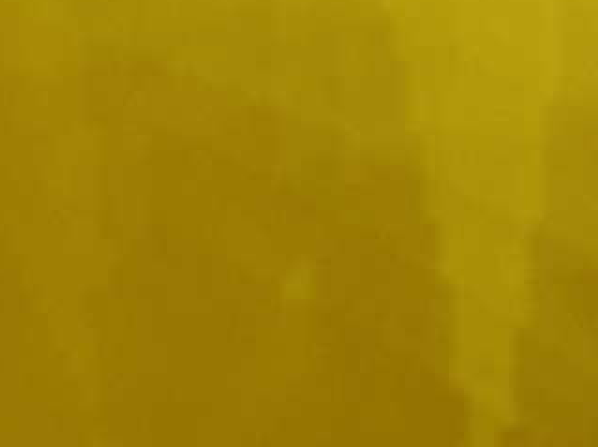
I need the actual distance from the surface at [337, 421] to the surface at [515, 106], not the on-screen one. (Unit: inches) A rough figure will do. Approximately 1 inch
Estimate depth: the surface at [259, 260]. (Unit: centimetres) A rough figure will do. Approximately 9 centimetres
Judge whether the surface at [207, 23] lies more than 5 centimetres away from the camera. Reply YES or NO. YES
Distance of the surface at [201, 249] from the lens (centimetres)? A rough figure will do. Approximately 8 centimetres
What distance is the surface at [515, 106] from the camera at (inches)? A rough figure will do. Approximately 3 inches
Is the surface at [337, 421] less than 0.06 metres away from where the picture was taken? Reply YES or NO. NO
